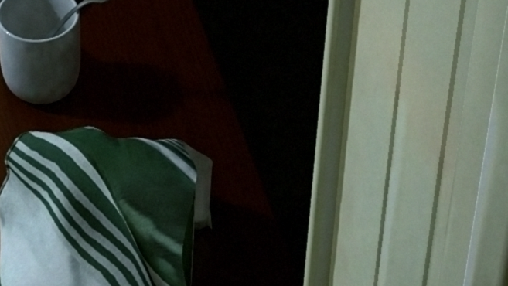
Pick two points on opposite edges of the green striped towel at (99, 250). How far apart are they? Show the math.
True size ≈ 17.3 cm
Opposite edges: (0, 250), (193, 250)
Apparent size = 193 − 0 = 193 px
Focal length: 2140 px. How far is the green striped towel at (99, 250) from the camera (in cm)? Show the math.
Depth = focal length × true size ÷ apparent size = 2140 × 17.3 ÷ 193 = 191.8 cm
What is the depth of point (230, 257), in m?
2.000
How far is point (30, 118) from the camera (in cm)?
214.2
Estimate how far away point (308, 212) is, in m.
2.855
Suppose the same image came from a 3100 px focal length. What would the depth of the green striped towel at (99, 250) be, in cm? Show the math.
Depth = focal length × true size ÷ apparent size = 3100 × 17.3 ÷ 193 = 277.9 cm
